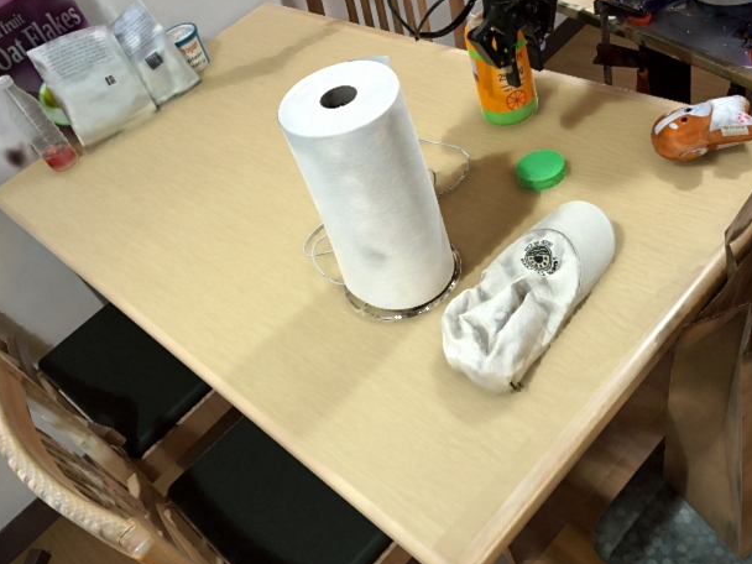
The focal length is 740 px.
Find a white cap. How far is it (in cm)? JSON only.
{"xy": [528, 318], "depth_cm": 84.2}
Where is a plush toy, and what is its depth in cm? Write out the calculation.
Location: (682, 139)
Opposite edges: (698, 104), (712, 149)
Span in pixels = √((712 − 698)² + (149 − 104)²) = 47 px
Actual span ≈ 6.4 cm
Distance = focal length × actual span ÷ span in pixels = 740 × 6.4 ÷ 47 = 100.8 cm
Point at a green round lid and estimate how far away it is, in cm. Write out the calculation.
Location: (533, 173)
Opposite edges: (515, 170), (564, 170)
Span in pixels = 564 − 515 = 49 px
Actual span ≈ 7.1 cm
Distance = focal length × actual span ÷ span in pixels = 740 × 7.1 ÷ 49 = 107.2 cm
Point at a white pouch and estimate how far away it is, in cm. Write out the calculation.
Location: (94, 53)
Opposite edges: (58, 104), (129, 62)
Span in pixels = √((129 − 58)² + (104 − 62)²) = 82 px
Actual span ≈ 15.6 cm
Distance = focal length × actual span ÷ span in pixels = 740 × 15.6 ÷ 82 = 140.8 cm
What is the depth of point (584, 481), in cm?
158.1
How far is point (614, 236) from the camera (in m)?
0.925
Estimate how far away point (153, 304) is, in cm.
111.2
